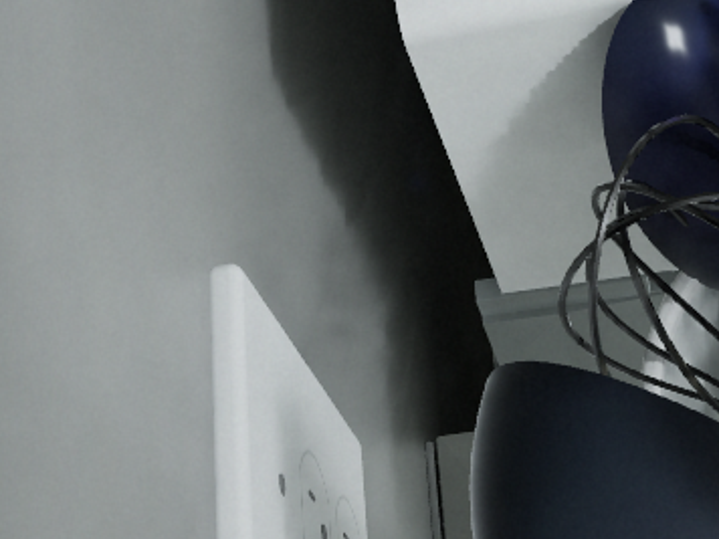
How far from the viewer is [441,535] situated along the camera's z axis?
2.105 feet

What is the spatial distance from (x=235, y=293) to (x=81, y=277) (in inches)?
3.23

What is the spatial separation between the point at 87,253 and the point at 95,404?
0.03 m

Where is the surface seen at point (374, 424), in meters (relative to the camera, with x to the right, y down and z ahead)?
(0.005, 0.049, 0.540)

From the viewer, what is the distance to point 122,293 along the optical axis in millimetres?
309

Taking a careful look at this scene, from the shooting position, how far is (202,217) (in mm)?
373

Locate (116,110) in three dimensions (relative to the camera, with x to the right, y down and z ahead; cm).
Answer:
(-4.6, -3.1, 32.2)

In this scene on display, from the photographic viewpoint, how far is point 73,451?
272 mm

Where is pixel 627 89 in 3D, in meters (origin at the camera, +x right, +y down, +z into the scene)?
(0.061, -0.041, 0.397)

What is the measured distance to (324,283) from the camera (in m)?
0.49

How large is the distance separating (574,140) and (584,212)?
0.04m

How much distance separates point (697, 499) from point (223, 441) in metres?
0.11

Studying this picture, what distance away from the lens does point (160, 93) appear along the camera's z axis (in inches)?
13.92

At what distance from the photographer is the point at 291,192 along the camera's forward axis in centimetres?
46.9

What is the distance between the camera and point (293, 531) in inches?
15.04

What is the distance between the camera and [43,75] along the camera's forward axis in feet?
0.93
